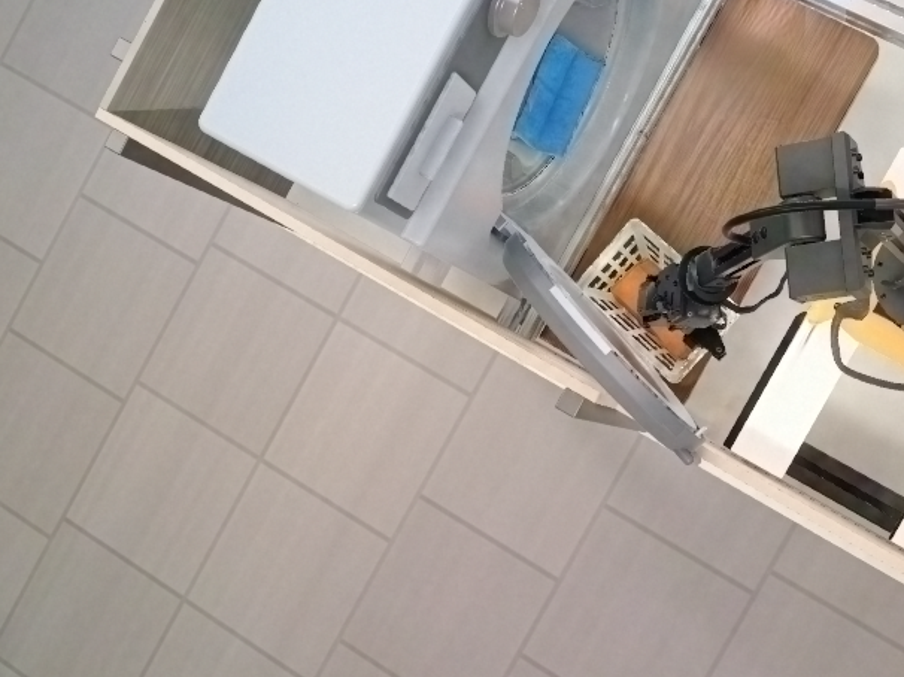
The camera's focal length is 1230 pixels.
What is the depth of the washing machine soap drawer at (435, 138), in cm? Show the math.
Real size ≈ 9.9 cm
Endpoints: (401, 204), (465, 83)
Size in pixels = √((465 - 401)² + (204 - 83)²) = 137 px
Depth = focal length · real size / size in pixels = 1230 · 9.9 / 137 = 88.9 cm
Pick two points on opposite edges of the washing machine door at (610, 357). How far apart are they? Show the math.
Real size ≈ 25.3 cm
Endpoints: (505, 241), (701, 458)
Size in pixels = √((701 - 505)² + (458 - 241)²) = 292 px
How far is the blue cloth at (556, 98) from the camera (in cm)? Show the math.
Real size ≈ 10.5 cm
Endpoints: (534, 149), (578, 49)
Size in pixels = √((578 - 534)² + (149 - 49)²) = 109 px
Depth = focal length · real size / size in pixels = 1230 · 10.5 / 109 = 118.5 cm
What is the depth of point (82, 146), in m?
2.453
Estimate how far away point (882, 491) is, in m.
1.283
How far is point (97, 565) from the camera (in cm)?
238.3
